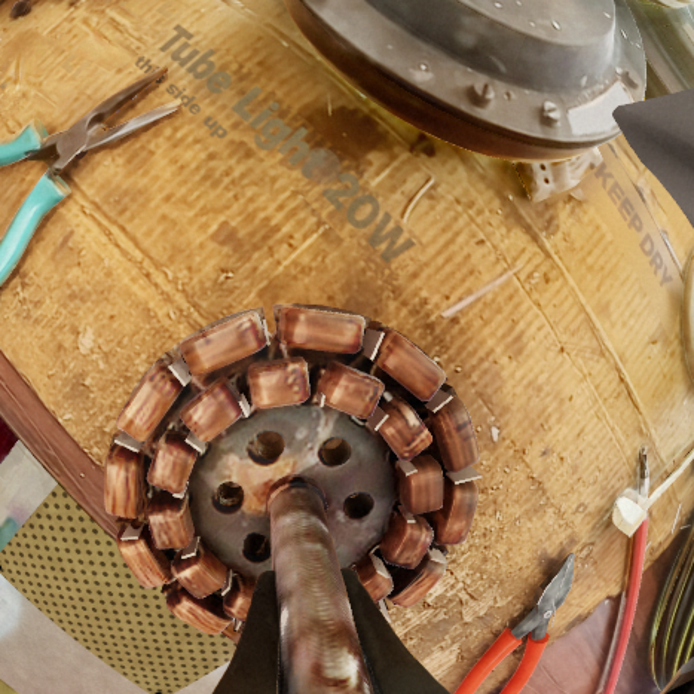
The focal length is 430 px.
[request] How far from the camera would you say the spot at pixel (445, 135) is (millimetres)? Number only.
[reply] 164
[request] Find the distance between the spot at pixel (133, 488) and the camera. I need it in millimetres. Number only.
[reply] 116
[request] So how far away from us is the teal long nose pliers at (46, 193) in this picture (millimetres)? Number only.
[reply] 162
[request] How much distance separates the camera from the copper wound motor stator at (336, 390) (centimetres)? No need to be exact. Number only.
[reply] 12
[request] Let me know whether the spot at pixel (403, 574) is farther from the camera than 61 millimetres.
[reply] Yes.
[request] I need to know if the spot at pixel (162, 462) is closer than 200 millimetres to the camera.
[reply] Yes.
